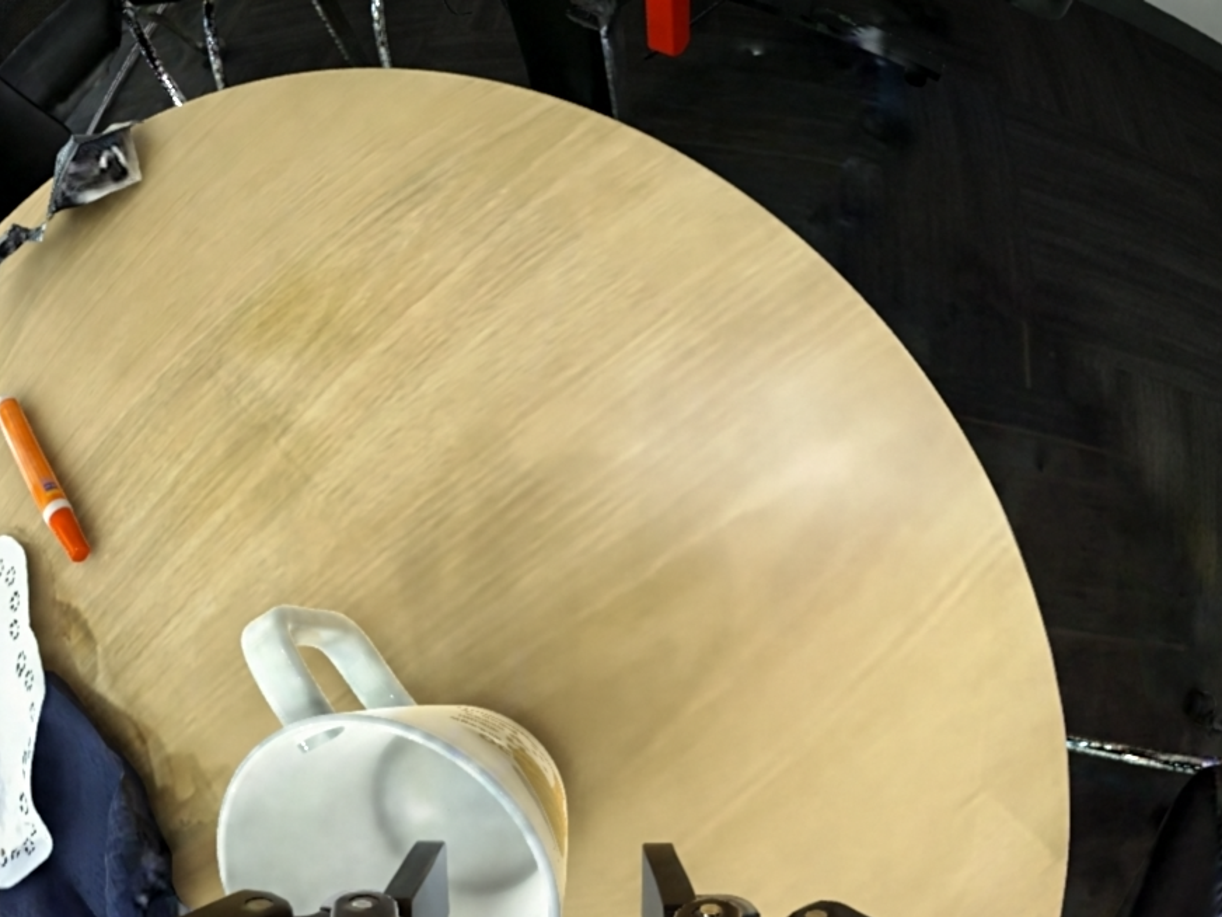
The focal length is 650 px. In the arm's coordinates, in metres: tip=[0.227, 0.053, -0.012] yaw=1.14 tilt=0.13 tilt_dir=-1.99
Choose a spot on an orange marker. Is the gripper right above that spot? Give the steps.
Orange marker: at (17, 421)
Spot straight below the gripper: (552, 860)
Offset right in the picture: about -0.309 m
Offset up in the picture: about 0.160 m
Picture right, in the arm's axes = (cos(yaw), sin(yaw)) = (cos(1.14), sin(1.14)) = (0.418, 0.909)
Picture up, in the arm's axes = (-sin(yaw), cos(yaw)) = (-0.909, 0.418)
Move = offset right * picture right + offset up * picture up = -0.309 * (0.418, 0.909) + 0.160 * (-0.909, 0.418) = (-0.275, -0.214) m
Target = tip + move = (0.227, 0.053) + (-0.275, -0.214) = (-0.048, -0.161) m
Length of the move = sqrt((-0.275)^2 + (-0.214)^2) = 0.348 m
Lined up (within 0.02 m)? 0.348 >= 0.02, so no
